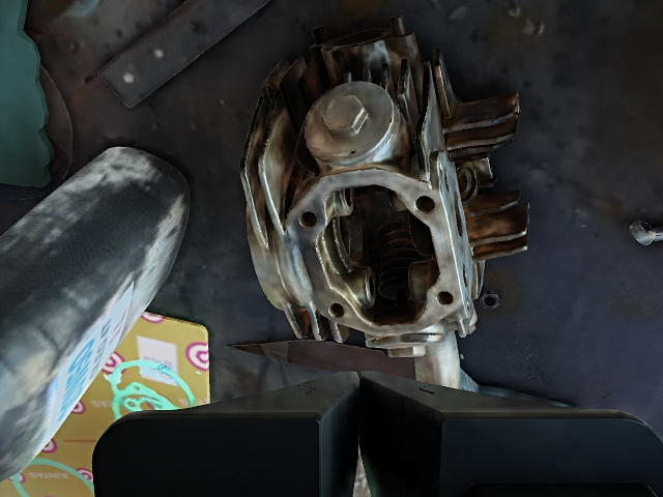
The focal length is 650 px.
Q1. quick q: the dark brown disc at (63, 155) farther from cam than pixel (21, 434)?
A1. Yes.

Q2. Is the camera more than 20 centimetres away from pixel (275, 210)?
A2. Yes.

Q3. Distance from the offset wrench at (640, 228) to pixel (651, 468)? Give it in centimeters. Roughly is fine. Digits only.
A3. 27

